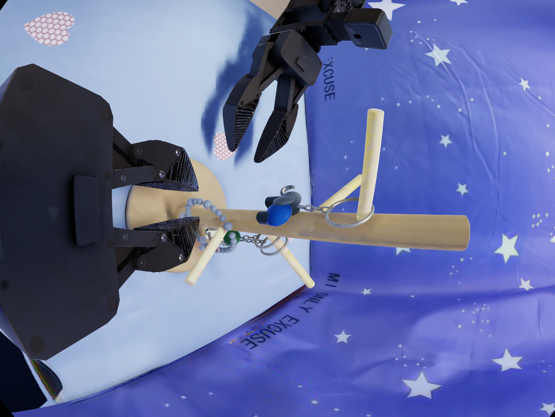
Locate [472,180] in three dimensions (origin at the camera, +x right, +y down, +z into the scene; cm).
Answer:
(31.3, -4.3, 28.5)

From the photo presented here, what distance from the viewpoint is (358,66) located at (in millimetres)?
389

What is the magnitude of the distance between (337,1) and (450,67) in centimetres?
21.4

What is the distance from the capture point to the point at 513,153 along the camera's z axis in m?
0.225

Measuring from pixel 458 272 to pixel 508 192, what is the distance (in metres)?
0.167

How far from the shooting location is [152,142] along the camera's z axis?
11.4 cm

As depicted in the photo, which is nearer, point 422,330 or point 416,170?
point 422,330

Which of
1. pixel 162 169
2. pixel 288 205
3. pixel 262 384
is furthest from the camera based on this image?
pixel 262 384

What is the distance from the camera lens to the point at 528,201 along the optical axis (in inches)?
8.71

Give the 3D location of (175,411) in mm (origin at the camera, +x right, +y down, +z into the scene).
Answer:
(-105, 207, 161)

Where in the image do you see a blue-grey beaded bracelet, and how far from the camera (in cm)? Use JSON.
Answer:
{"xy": [209, 203], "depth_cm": 19.3}

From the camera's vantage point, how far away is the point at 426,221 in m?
0.105

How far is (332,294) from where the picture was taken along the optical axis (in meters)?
0.442

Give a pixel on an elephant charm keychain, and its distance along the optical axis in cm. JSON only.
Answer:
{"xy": [292, 200], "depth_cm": 15.2}

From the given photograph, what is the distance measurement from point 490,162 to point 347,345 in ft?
1.173

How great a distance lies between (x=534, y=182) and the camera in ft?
0.679

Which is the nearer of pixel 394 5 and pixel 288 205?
pixel 288 205

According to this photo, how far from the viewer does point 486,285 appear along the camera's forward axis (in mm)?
282

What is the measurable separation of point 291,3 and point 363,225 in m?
0.356
